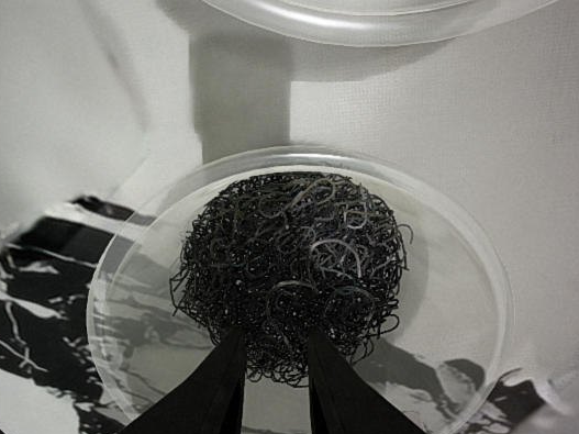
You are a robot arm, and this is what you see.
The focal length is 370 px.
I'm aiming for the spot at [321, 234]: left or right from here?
The spot at [321, 234] lies to the gripper's right.
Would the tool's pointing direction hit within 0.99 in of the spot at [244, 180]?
No
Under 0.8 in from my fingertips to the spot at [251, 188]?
No
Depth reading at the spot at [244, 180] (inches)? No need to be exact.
The depth of the spot at [244, 180] is 4 in.
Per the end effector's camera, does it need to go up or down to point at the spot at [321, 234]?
To aim directly at the spot at [321, 234], the end effector must shift, in its own camera frame, up.
